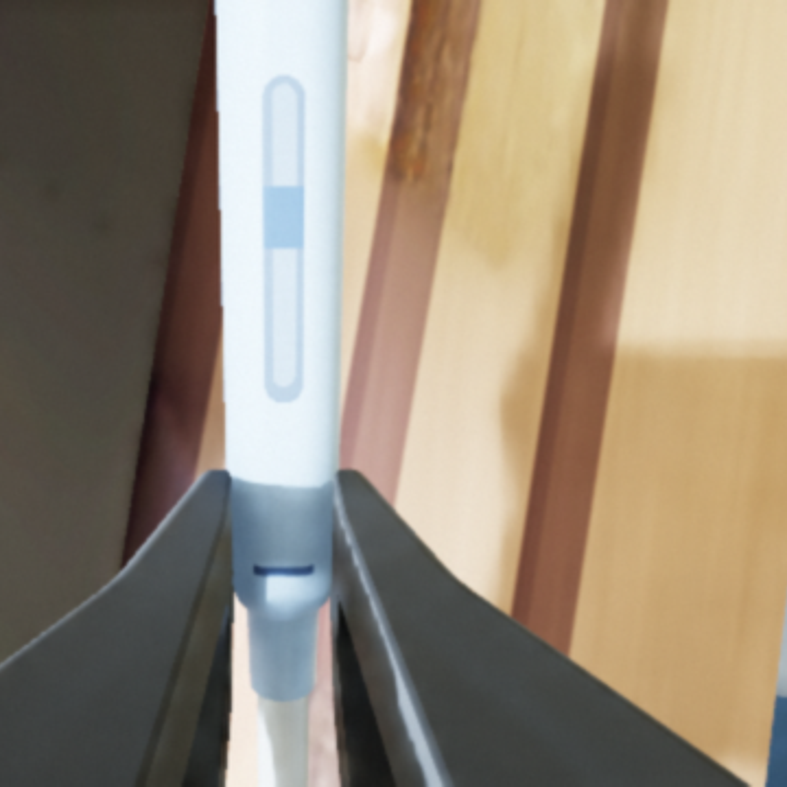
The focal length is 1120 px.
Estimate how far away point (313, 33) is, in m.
0.098
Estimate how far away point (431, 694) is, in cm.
6.9
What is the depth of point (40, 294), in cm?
17.5
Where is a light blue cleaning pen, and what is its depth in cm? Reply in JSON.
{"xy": [294, 355], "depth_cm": 10.9}
